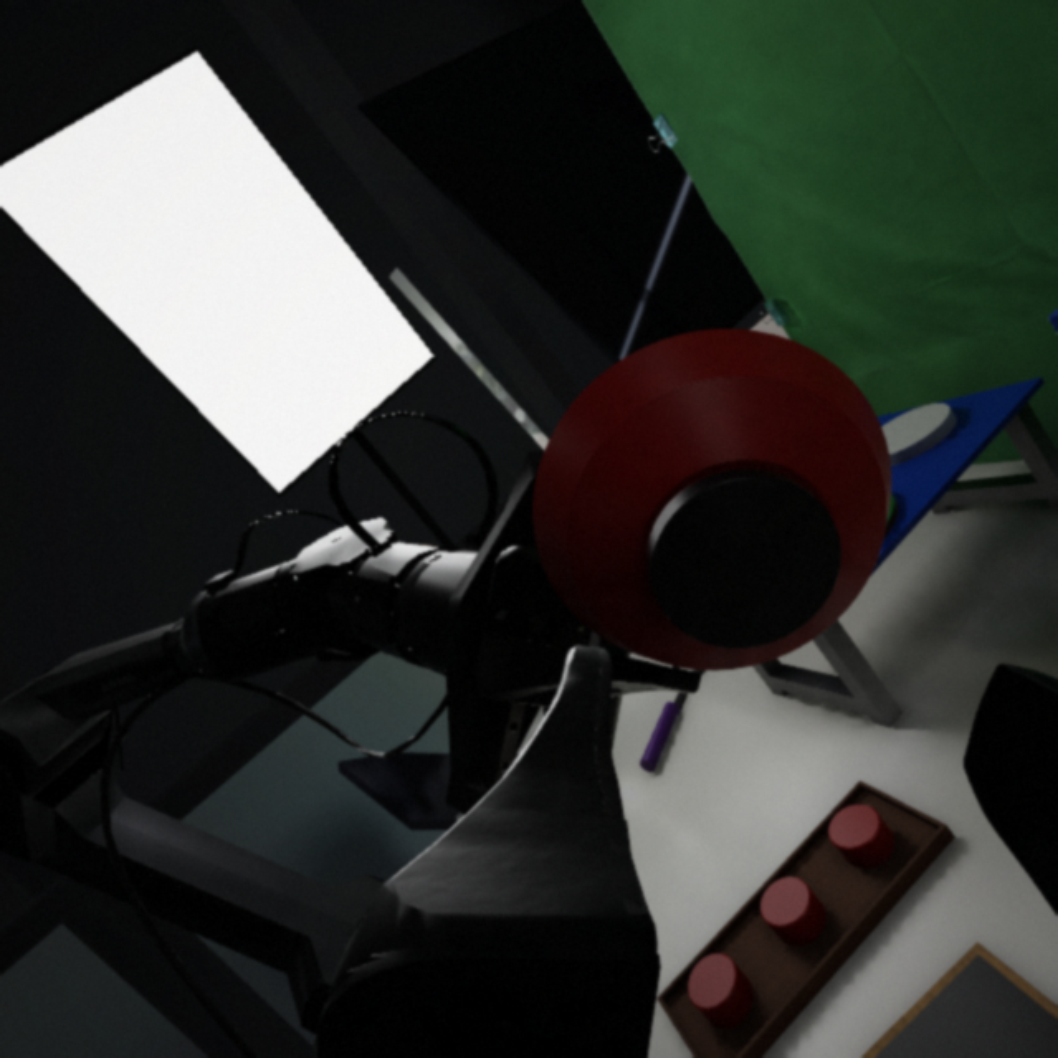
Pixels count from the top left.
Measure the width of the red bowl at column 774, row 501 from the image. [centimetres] Something like 9.4 centimetres.
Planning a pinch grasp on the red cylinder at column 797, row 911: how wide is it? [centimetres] About 3.5 centimetres across.
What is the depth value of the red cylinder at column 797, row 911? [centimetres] The camera is 43.3 centimetres from the red cylinder at column 797, row 911.
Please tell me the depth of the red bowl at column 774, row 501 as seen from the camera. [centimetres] I'd estimate 16.1 centimetres.
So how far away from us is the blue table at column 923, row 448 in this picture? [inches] Looks like 24.0 inches.
